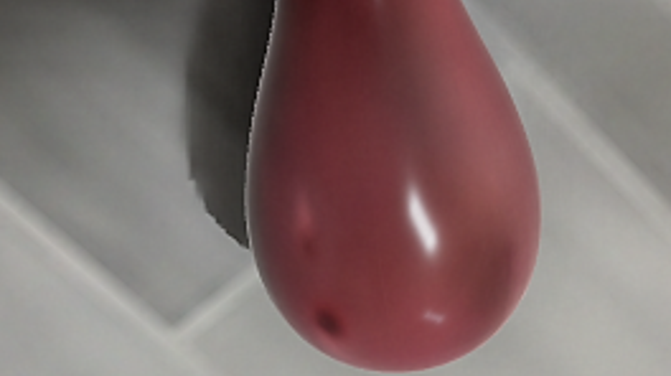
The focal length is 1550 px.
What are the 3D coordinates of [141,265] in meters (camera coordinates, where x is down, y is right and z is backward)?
(0.011, -0.028, -0.223)

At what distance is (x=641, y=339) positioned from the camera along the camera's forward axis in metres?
0.232

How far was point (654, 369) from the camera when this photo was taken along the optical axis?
0.769 feet

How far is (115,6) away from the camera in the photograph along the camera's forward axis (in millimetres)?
203

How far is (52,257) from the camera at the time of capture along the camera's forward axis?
0.728ft

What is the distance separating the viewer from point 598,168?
0.712 ft

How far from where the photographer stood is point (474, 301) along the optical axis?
185 millimetres

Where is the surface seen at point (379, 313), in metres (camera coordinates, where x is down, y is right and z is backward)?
(0.015, 0.005, -0.183)

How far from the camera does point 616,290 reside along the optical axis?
22.7 centimetres

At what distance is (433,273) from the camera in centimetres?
18.1

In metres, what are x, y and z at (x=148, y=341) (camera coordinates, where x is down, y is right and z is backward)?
(0.023, -0.028, -0.229)

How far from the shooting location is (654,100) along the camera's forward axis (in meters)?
0.212
